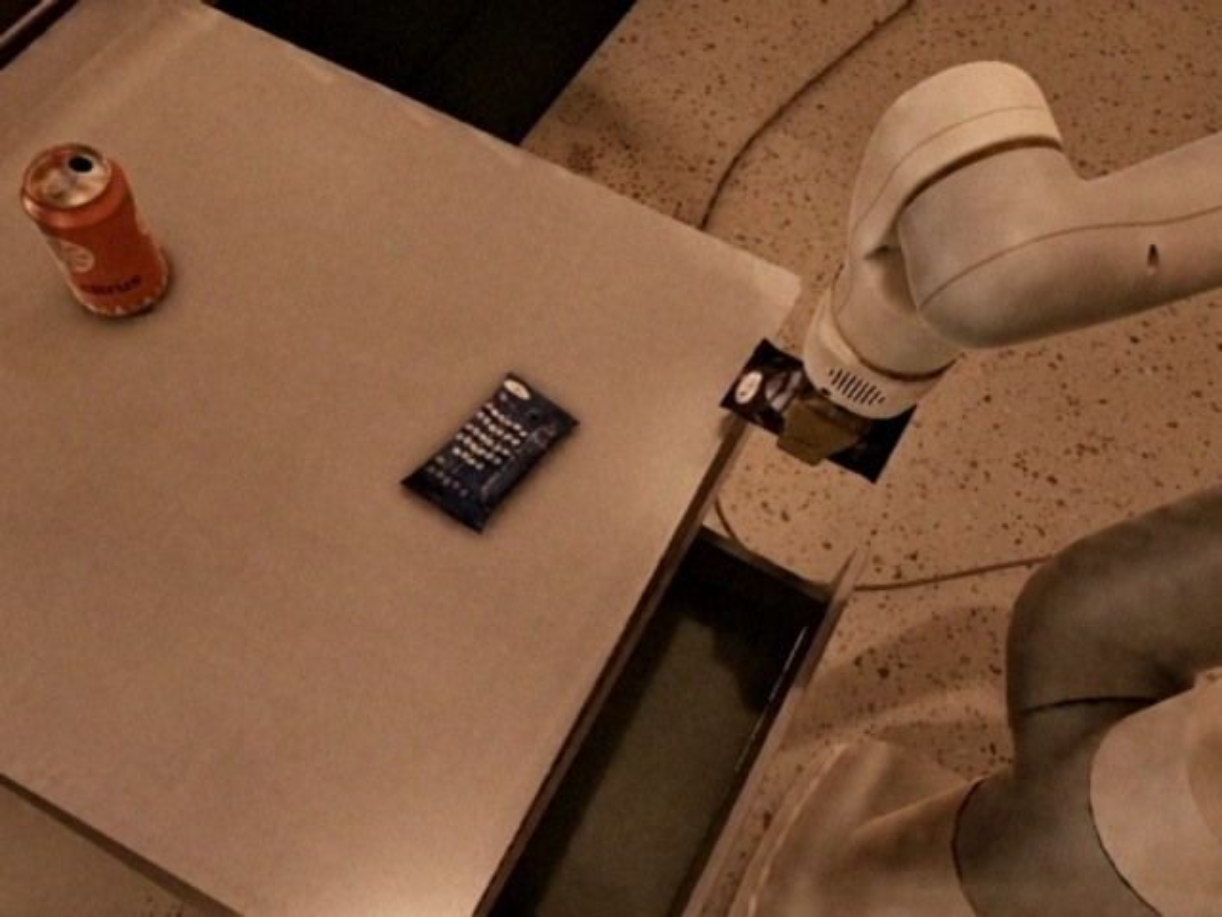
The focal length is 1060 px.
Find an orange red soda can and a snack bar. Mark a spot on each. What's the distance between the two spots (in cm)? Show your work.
Orange red soda can: pixel (63, 182), depth ≈ 70.1 cm
Snack bar: pixel (489, 438), depth ≈ 76.2 cm
Difference in the image plane ≈ 32.1 cm
Depth difference = 76.2 - 70.1 = 6.1 cm
Total distance = √(difference in the image plane² + depth difference²) = √(32.1² + 6.1²) = 32.7 cm
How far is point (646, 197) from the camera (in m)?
2.020
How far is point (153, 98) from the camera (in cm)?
89.7
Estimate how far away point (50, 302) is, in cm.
79.5
